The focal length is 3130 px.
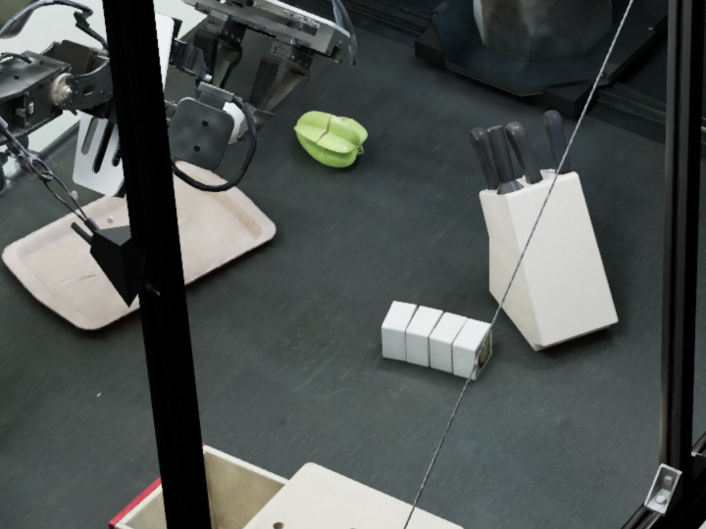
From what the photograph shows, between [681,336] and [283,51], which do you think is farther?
[283,51]

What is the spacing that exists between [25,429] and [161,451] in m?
0.819

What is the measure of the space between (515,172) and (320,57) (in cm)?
26.8

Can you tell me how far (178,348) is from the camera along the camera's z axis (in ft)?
5.996

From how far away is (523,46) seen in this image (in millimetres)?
2979

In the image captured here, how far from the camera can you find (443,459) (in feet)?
8.598

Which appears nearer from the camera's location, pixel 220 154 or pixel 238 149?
pixel 220 154

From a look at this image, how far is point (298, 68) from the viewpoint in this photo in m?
2.614

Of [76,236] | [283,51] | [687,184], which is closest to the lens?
[687,184]

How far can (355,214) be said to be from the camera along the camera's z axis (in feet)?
9.442

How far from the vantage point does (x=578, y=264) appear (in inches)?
106.07

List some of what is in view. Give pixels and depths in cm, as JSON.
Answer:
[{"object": "small white block", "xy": [393, 323], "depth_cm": 270.0}, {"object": "kitchen knife", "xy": [530, 170], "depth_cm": 268.2}, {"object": "dark handled knife", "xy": [556, 140], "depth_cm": 268.9}]

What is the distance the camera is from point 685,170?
2337 mm

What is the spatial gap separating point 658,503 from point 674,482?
21mm

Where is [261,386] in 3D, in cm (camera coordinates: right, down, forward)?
(-7.9, 10.5, 270.2)

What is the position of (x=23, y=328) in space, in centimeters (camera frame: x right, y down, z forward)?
(-29.3, 5.7, 277.6)

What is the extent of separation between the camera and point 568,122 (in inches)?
116.80

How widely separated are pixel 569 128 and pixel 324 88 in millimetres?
246
